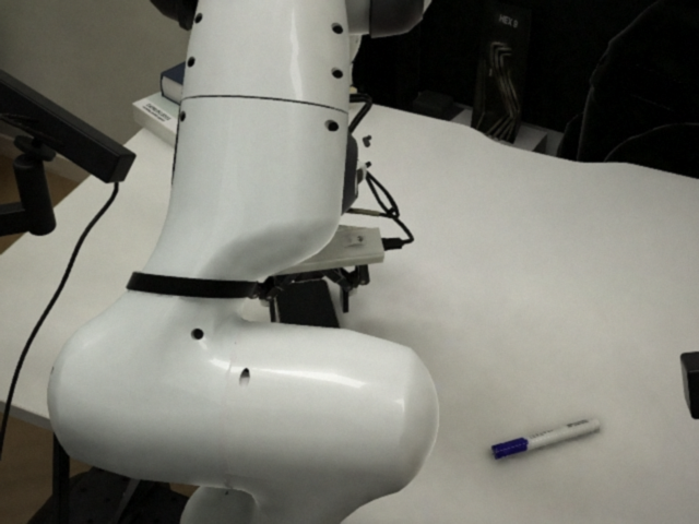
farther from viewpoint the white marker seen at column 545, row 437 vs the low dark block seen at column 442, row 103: low dark block
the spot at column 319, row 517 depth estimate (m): 0.73
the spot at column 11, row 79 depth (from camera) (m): 1.07
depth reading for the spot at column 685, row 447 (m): 1.28
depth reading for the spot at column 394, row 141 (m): 1.78
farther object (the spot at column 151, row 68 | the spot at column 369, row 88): spot at column 151, row 68
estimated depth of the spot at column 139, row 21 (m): 2.55
